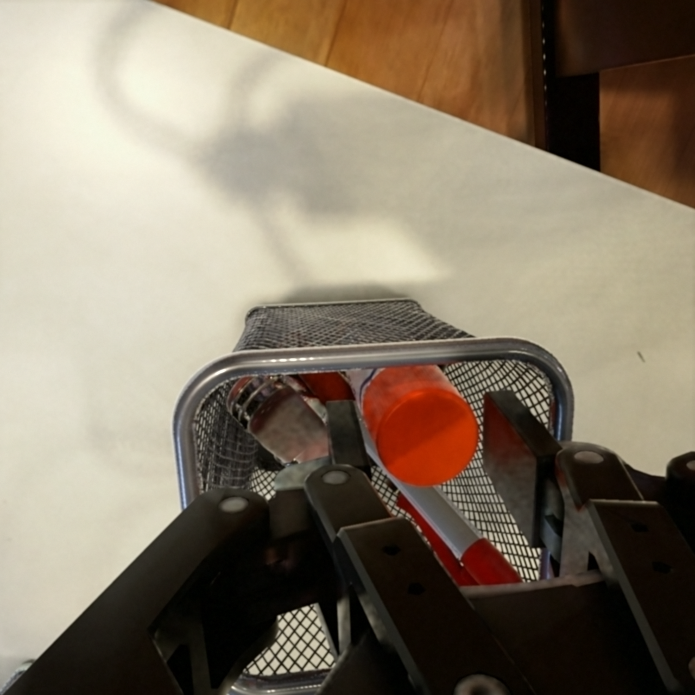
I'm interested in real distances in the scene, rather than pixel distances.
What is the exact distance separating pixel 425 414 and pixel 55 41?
17.8 cm

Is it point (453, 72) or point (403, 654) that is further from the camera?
point (453, 72)

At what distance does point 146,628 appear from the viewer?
0.288ft

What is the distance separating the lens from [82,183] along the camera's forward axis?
24.2cm

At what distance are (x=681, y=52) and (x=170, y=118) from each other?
502 mm

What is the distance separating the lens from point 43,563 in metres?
0.28

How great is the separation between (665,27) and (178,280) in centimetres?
53.2

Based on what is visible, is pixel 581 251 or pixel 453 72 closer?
pixel 581 251

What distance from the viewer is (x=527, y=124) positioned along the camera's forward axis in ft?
3.22

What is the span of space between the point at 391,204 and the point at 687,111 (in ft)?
3.08

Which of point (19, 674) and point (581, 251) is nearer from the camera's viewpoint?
point (581, 251)

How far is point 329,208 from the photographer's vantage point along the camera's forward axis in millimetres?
255

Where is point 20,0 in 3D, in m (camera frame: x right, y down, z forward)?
(-0.108, -0.114, 0.223)

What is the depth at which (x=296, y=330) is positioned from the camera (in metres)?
0.20

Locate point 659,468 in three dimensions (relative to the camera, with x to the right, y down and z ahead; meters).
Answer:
(0.142, 0.055, 0.309)

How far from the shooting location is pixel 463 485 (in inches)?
9.47

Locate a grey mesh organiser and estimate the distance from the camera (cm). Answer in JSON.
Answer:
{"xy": [255, 355], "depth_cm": 15.5}

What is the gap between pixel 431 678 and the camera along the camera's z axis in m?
0.07
